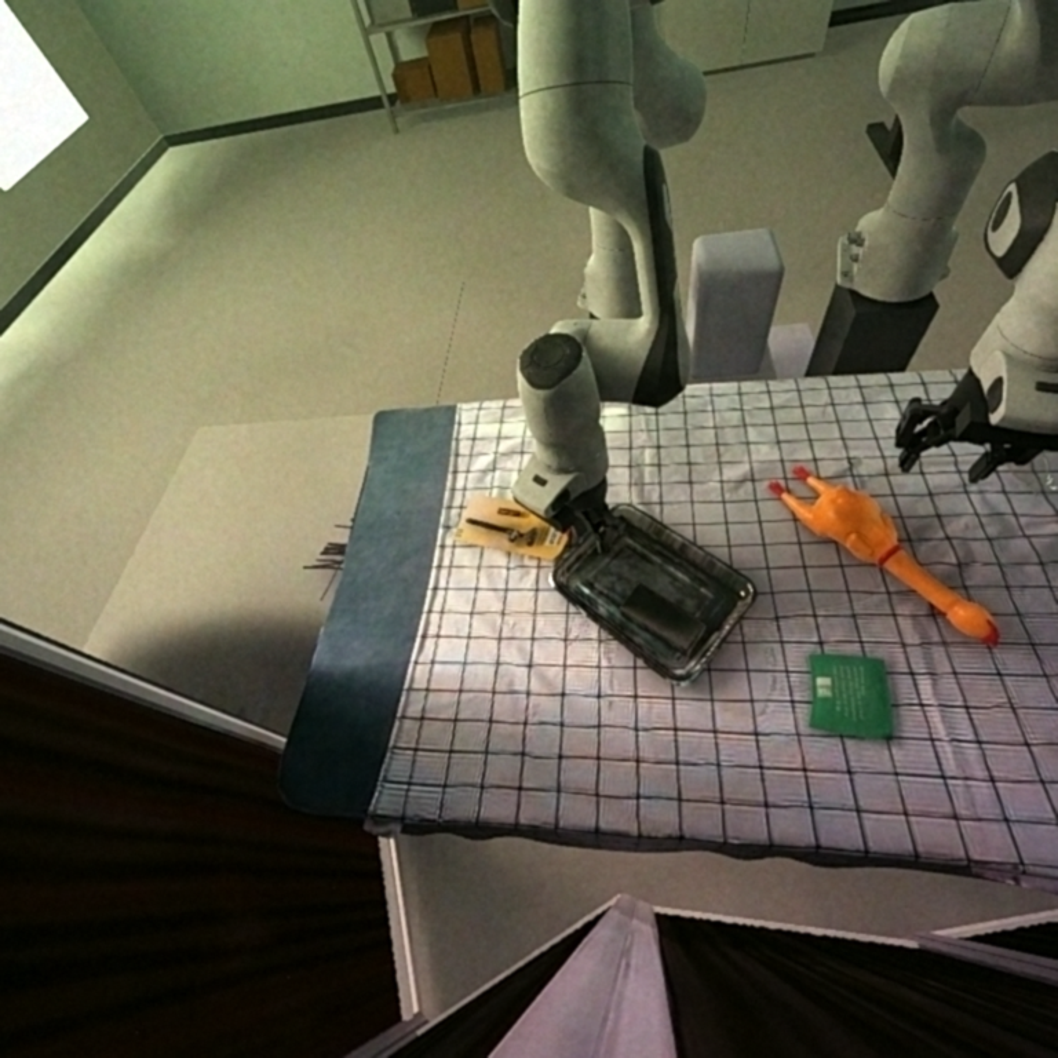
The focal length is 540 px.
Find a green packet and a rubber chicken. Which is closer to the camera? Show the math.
Green packet: at (836, 692), depth ~ 65.6 cm
Rubber chicken: at (839, 513), depth ~ 72.4 cm
Compare the depths: 65.6 < 72.4
Closer: green packet
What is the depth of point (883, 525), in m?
0.715
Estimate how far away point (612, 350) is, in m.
0.601
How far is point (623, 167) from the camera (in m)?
0.512
